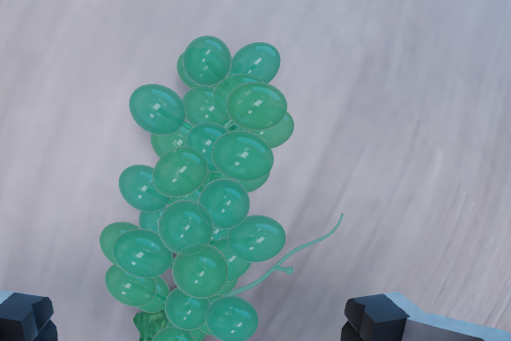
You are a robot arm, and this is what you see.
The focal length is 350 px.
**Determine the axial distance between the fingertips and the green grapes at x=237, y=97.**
Approx. 2.8 cm.

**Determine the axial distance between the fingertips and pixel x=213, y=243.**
Approx. 4.7 cm.

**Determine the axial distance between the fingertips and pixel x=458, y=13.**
Approx. 7.4 cm.

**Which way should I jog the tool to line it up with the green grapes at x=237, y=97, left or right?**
The green grapes at x=237, y=97? right.

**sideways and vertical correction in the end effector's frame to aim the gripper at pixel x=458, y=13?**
To line the gripper up with pixel x=458, y=13 in its own frame, it should move 14.7 cm right and 12.4 cm up.

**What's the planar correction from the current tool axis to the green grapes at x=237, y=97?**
Move the gripper 1.2 cm right and 6.1 cm up.

